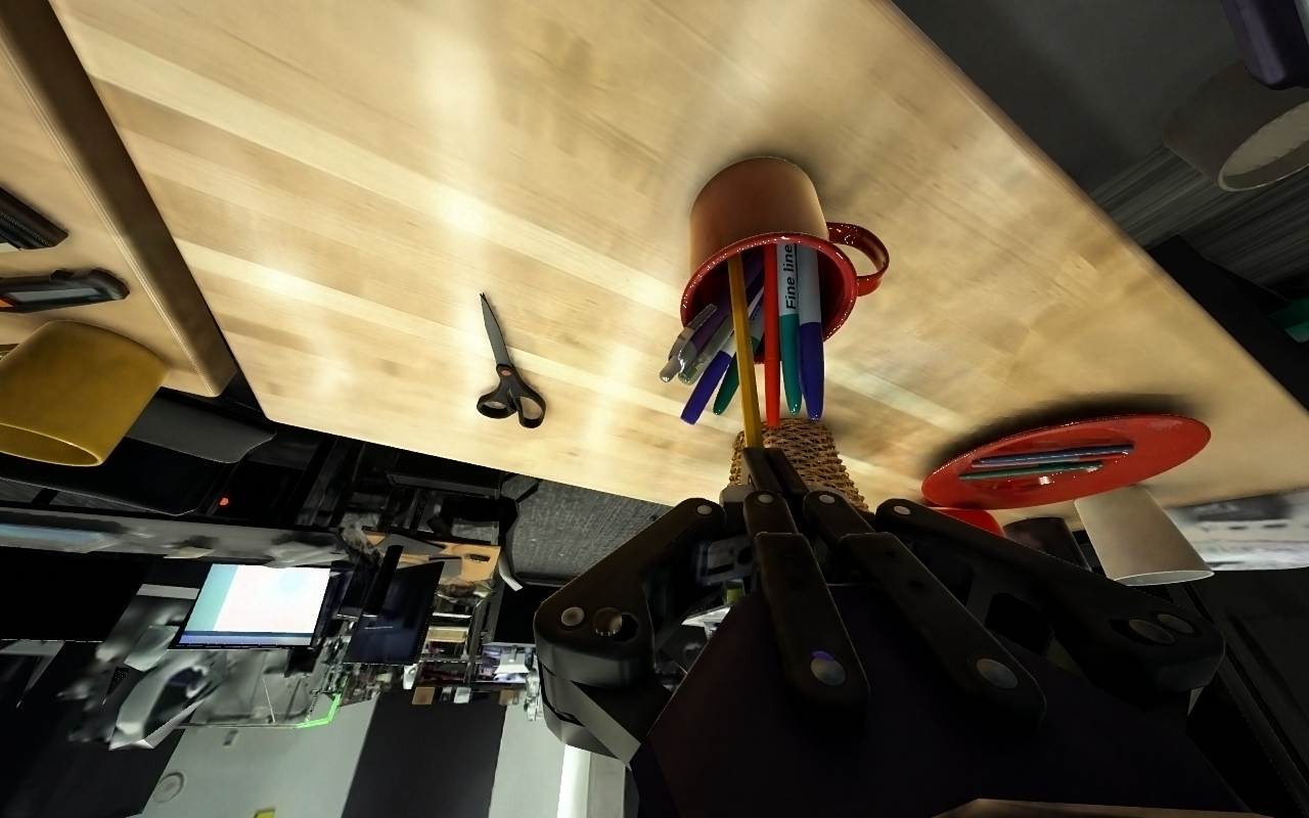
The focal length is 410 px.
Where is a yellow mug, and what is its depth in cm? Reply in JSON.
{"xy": [62, 420], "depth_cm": 32.9}
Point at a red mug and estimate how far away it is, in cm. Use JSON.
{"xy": [751, 216], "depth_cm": 20.2}
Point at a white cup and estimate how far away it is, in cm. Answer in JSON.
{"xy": [1140, 552], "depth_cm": 54.9}
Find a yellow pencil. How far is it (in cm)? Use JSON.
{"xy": [743, 351], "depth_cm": 18.9}
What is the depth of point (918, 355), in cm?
36.8
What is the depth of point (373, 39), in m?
0.193
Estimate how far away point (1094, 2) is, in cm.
84.2
